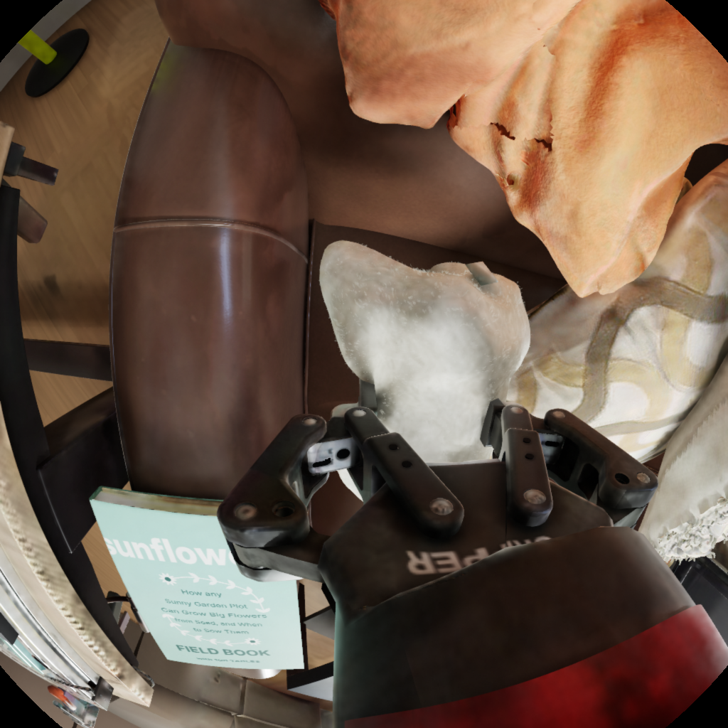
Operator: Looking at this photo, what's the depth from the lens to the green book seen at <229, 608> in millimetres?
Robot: Roughly 206 millimetres.
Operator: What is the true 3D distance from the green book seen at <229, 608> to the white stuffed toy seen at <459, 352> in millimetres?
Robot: Roughly 275 millimetres.
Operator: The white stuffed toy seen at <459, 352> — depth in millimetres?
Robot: Roughly 124 millimetres.
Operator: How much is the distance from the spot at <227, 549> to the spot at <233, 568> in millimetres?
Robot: Roughly 21 millimetres.
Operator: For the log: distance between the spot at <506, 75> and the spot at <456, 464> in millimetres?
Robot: Roughly 182 millimetres.
